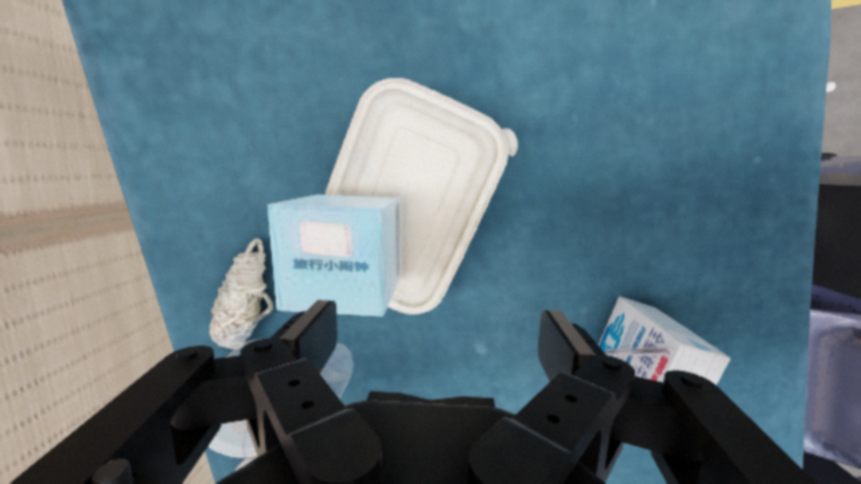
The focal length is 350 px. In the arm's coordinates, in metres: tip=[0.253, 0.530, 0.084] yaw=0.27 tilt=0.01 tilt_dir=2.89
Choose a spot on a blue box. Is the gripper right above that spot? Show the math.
Blue box: pixel (345, 234)
Going straight down, the gripper lands at: (443, 244)
Gap right in the image ≈ -0.060 m
Gap up in the image ≈ 0.023 m
Image right, in the arm's axes = (cos(yaw), sin(yaw)) = (cos(0.27), sin(0.27)) = (0.964, 0.267)
Image up, in the arm's axes = (-sin(yaw), cos(yaw)) = (-0.267, 0.964)
Move = gap right · image right + gap up · image up = -0.060 · (0.964, 0.267) + 0.023 · (-0.267, 0.964) = (-0.064, 0.006) m
Goal = tip + move = (0.253, 0.530) + (-0.064, 0.006) = (0.189, 0.536) m
Length of the move = √((-0.064)² + 0.006²) = 0.064 m
Lined up (within 0.02 m)? 0.064 ≥ 0.02, so no
